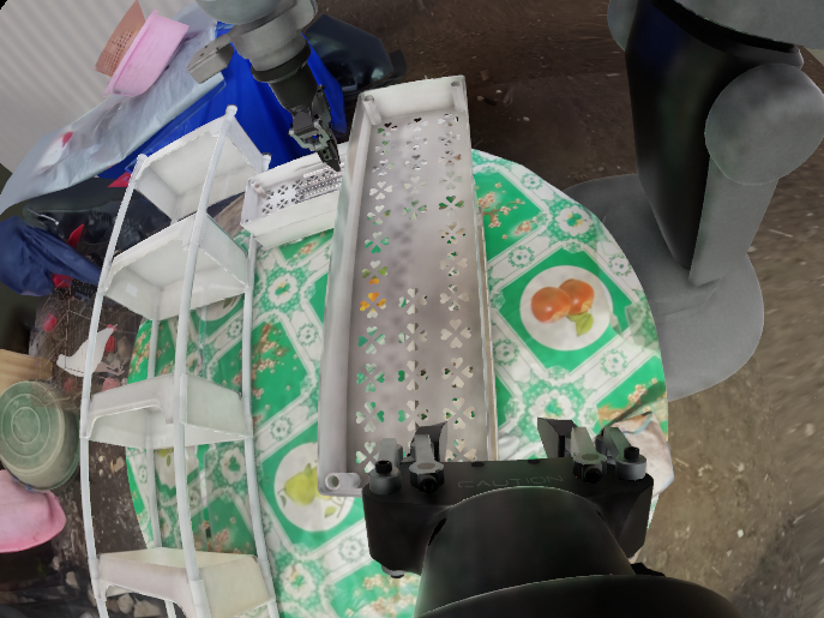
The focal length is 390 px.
**Question:** Would the hand remain short of the tray @ x=304, y=210 following a 13 centimetres forward move along its axis?
**Answer:** Yes

**Question:** Q: lateral offset of the tray @ x=304, y=210 from the end effector's fingertips. No need to be exact.
**Answer:** Left by 25 centimetres

**Question:** Work out how much the end effector should move sideways and vertically to point at pixel x=439, y=415. No need to be exact.
**Answer:** Left by 3 centimetres and up by 0 centimetres

**Question:** tcp to pixel x=462, y=295 along the approach axis, how far
No need to be exact.
**Answer:** 27 centimetres

